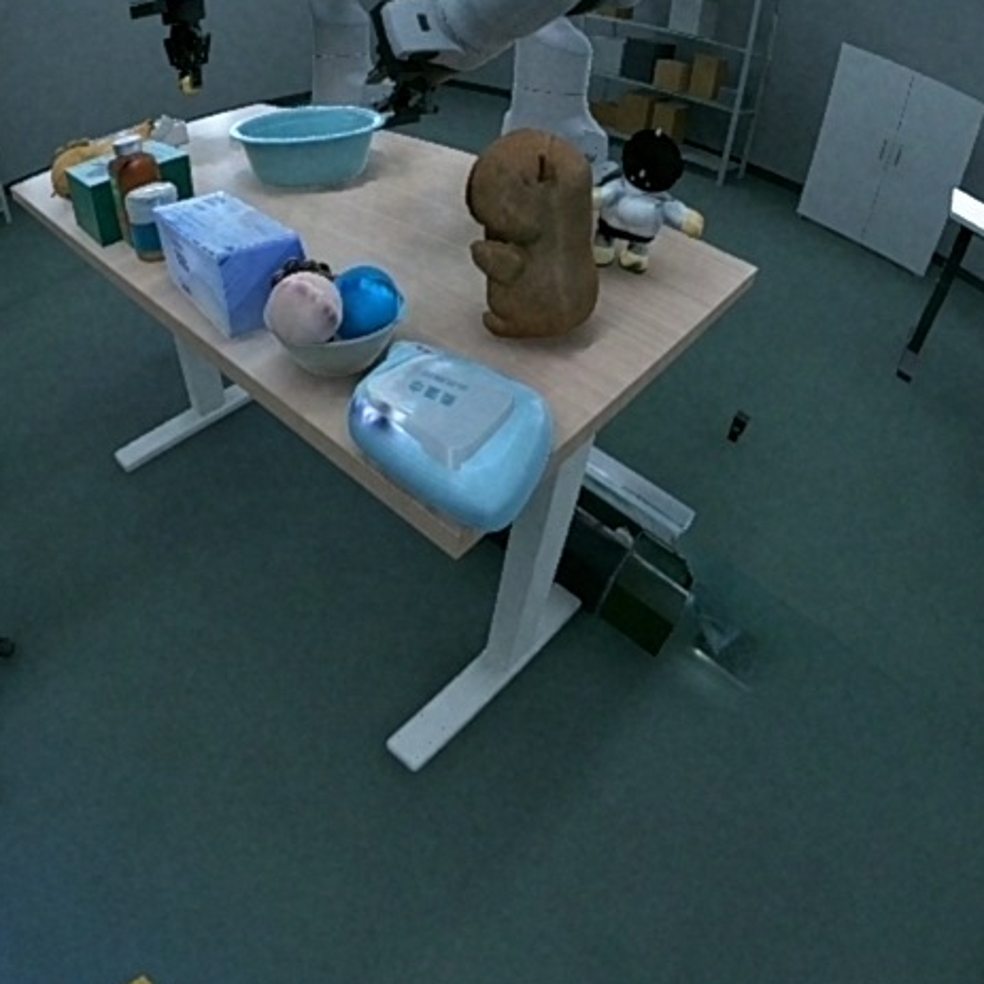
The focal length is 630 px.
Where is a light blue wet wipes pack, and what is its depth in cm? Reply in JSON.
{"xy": [466, 462], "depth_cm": 40.6}
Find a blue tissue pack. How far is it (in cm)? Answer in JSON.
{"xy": [198, 236], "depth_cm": 53.5}
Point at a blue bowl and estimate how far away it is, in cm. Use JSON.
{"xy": [296, 160], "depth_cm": 81.3}
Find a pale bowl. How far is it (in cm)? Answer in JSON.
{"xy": [341, 358], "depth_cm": 49.6}
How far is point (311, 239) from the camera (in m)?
0.73
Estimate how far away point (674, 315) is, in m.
0.64
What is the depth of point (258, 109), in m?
1.30
